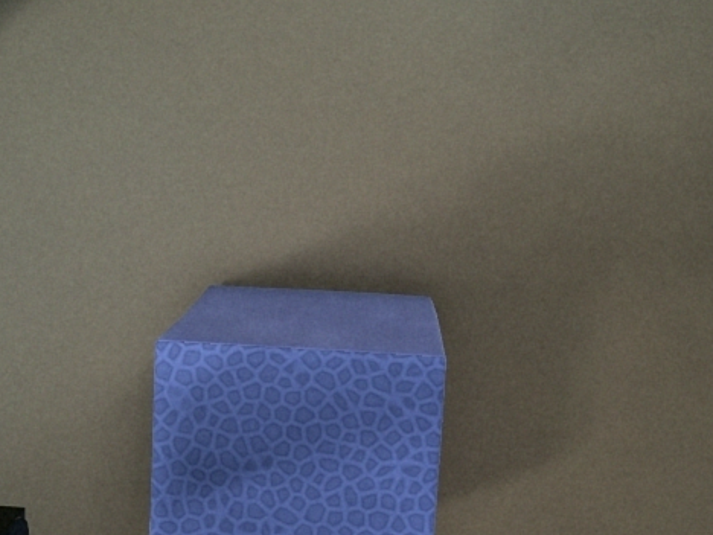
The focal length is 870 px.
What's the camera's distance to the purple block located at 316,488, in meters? 0.182 meters
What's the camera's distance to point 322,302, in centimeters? 22.0 centimeters
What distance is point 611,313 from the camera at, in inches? 9.3 inches
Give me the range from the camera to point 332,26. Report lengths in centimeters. 22.6 centimeters
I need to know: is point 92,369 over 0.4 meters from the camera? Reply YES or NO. NO
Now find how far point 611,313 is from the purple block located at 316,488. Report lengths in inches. 3.9 inches
